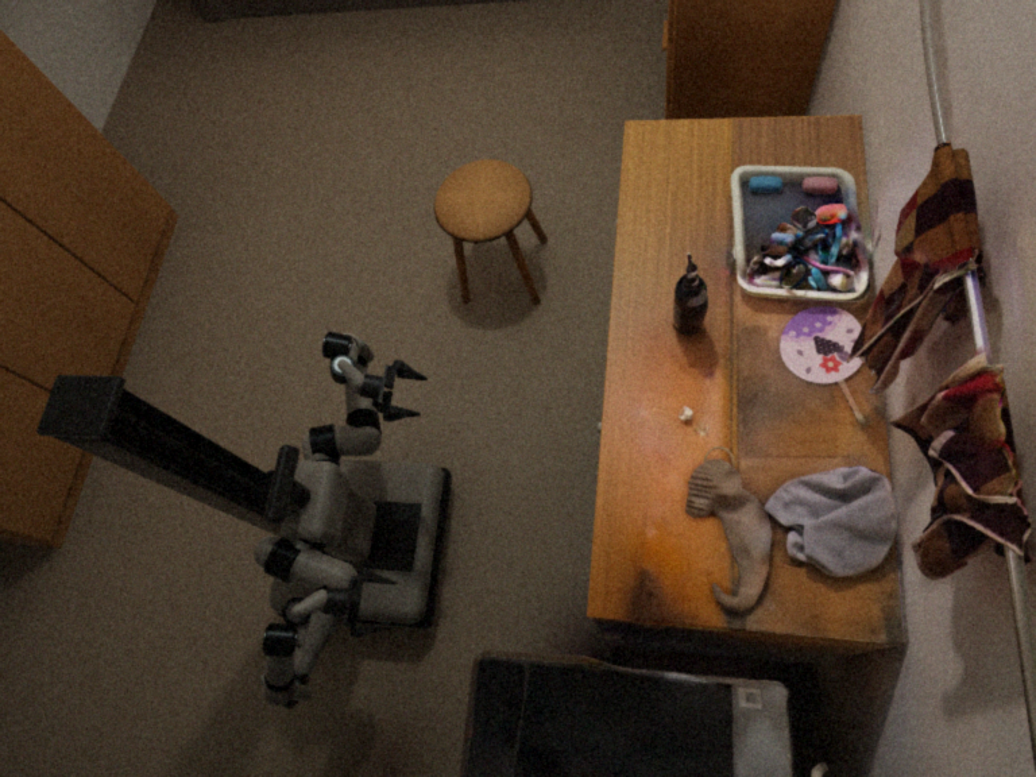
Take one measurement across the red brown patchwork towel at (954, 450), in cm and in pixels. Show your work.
Actual span ≈ 21.9 cm
Opposite edges: (943, 383), (974, 558)
Span in pixels = sqrt((974 - 943)^2 + (558 - 383)^2) = 178 px
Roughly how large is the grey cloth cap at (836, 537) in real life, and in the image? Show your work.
Actual span ≈ 18.7 cm
Opposite edges: (822, 472), (844, 575)
Span in pixels = sqrt((844 - 822)^2 + (575 - 472)^2) = 105 px
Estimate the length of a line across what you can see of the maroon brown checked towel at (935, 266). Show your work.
Actual span ≈ 33.7 cm
Opposite edges: (895, 380), (971, 170)
Span in pixels = sqrt((971 - 895)^2 + (380 - 170)^2) = 223 px
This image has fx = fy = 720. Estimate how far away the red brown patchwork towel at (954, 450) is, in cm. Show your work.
Depth = focal length * actual span / span in pixels = 720 * 21.9 / 178 = 88.6 cm
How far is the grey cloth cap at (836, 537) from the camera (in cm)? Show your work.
Depth = focal length * actual span / span in pixels = 720 * 18.7 / 105 = 128.2 cm
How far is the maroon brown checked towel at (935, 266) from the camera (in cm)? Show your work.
Depth = focal length * actual span / span in pixels = 720 * 33.7 / 223 = 108.8 cm
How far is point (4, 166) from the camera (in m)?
2.201
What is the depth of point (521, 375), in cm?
247.6
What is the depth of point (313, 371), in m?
2.618
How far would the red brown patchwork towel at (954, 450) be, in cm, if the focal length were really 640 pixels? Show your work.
Depth = focal length * actual span / span in pixels = 640 * 21.9 / 178 = 78.7 cm
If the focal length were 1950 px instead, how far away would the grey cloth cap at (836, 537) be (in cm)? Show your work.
Depth = focal length * actual span / span in pixels = 1950 * 18.7 / 105 = 347.3 cm
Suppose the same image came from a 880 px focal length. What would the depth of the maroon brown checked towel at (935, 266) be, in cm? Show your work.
Depth = focal length * actual span / span in pixels = 880 * 33.7 / 223 = 133.0 cm
